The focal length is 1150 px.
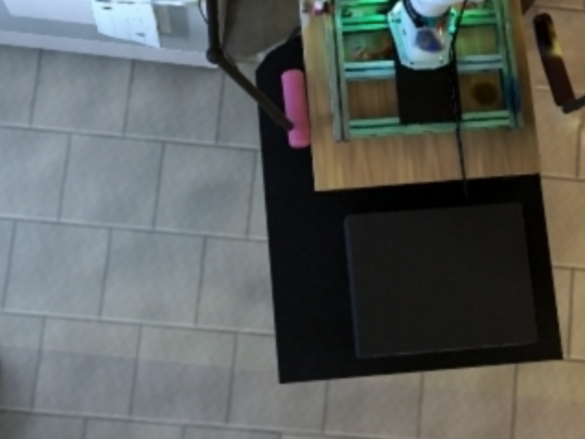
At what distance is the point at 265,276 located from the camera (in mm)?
3753

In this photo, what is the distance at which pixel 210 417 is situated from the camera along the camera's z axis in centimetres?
367.0

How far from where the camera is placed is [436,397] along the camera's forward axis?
3726 millimetres

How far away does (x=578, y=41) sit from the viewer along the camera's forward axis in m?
3.954

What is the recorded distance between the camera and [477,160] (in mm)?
3105

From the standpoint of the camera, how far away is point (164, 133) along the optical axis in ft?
12.495

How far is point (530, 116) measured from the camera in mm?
3135

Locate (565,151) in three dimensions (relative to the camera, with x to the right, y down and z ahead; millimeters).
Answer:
(926, -230, 3886)

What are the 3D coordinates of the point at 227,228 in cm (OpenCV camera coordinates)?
(-21.3, 3.0, 377.1)

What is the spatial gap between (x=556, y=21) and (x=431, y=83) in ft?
3.530

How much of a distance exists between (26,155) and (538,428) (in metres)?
1.879

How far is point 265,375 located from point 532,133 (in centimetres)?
119.0

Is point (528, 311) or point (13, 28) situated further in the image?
point (13, 28)

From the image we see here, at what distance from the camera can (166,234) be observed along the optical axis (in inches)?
147.83

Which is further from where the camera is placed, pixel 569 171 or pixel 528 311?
pixel 569 171

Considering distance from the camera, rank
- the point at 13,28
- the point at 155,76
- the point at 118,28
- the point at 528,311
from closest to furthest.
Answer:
the point at 528,311 → the point at 118,28 → the point at 13,28 → the point at 155,76

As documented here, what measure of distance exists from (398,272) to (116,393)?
43.24 inches
